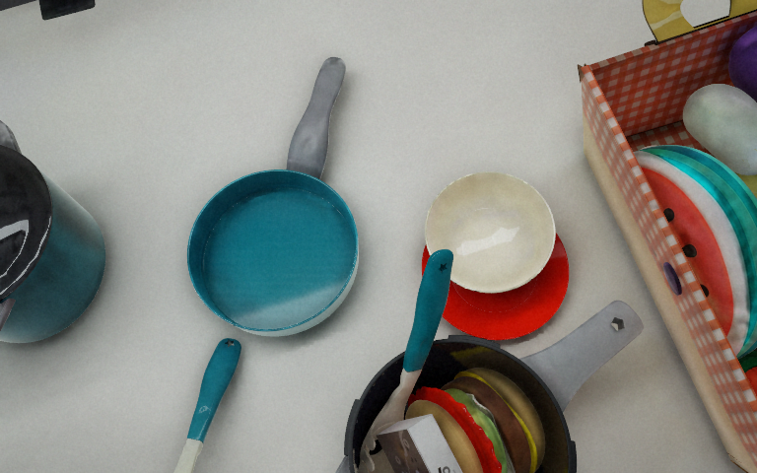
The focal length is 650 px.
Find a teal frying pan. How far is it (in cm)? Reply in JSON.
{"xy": [244, 254], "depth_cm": 45.7}
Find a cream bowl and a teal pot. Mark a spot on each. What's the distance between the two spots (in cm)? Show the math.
Cream bowl: at (485, 238), depth ≈ 44.7 cm
Teal pot: at (62, 299), depth ≈ 42.0 cm
Gap in the image plane ≈ 27.9 cm
Depth gap = 44.7 − 42.0 = 2.7 cm
Distance = √(gap in the image plane² + depth gap²) = √(27.9² + 2.7²) = 28.0 cm
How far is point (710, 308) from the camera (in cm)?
33.5
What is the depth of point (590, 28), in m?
0.508
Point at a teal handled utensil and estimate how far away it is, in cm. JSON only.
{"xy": [442, 263], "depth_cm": 32.1}
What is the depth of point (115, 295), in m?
0.456
